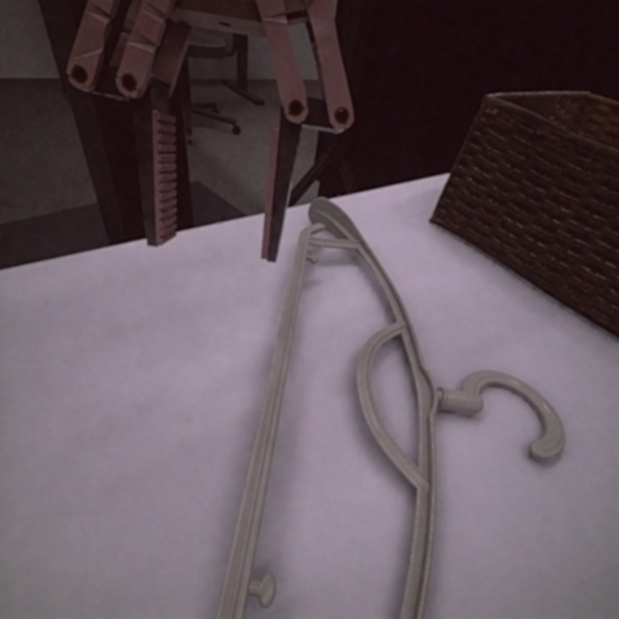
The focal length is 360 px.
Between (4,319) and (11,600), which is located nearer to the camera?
(11,600)

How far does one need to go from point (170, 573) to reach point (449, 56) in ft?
5.044

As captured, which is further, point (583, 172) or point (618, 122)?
point (618, 122)

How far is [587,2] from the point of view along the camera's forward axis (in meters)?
0.941

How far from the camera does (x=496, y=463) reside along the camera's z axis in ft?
0.686

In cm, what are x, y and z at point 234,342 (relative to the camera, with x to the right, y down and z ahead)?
(-5.1, 2.2, 24.9)

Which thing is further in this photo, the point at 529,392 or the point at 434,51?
the point at 434,51

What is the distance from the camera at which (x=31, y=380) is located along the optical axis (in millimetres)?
208

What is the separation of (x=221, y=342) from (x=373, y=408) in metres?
0.110

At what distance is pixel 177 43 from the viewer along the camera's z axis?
15.6cm

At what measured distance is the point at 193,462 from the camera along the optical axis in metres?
0.186

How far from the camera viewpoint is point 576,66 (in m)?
1.004

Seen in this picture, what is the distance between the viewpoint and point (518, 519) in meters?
0.188

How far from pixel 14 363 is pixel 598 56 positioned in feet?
4.598

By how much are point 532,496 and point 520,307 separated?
0.175 metres

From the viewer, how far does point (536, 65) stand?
106.2 centimetres

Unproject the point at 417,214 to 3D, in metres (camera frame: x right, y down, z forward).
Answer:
(0.128, -0.113, 0.430)
